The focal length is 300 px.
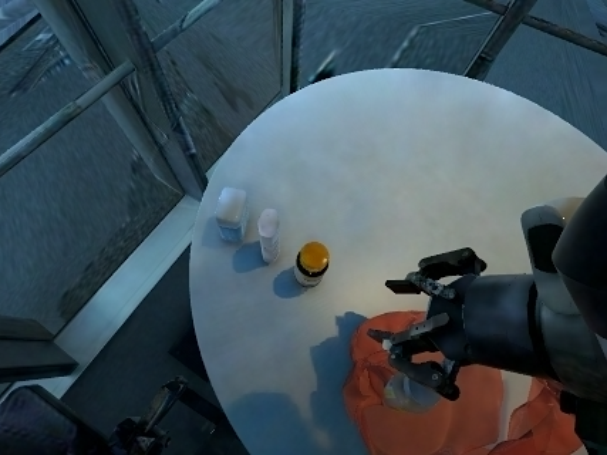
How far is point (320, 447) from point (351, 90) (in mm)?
681

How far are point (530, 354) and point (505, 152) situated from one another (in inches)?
22.48

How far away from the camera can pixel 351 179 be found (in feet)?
1.917

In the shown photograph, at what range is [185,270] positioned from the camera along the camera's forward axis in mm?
1540

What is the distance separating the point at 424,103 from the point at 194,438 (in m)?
1.525

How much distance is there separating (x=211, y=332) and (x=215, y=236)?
15.9cm

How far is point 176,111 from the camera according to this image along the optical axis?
1.043 m

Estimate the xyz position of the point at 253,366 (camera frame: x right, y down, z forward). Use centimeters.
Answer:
(-7.5, 20.7, 43.8)

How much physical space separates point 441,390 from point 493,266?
367 millimetres

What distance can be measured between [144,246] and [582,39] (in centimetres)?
201.9

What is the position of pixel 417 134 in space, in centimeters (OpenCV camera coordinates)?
(24.3, -20.0, 64.3)

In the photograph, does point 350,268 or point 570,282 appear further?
point 350,268

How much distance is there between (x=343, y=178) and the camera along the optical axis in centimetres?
58.4

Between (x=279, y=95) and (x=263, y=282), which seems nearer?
(x=263, y=282)

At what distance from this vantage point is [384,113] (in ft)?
2.170

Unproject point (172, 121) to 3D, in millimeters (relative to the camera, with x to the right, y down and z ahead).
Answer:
(-473, -383, 1050)

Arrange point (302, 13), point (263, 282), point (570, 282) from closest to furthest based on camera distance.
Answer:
point (570, 282)
point (263, 282)
point (302, 13)

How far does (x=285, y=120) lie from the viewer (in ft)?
2.079

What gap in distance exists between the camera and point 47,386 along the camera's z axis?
128.1 centimetres

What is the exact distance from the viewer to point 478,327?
0.746 ft

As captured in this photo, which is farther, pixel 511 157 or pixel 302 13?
pixel 302 13

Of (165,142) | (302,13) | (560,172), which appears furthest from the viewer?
(302,13)

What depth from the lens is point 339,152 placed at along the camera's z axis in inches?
23.96
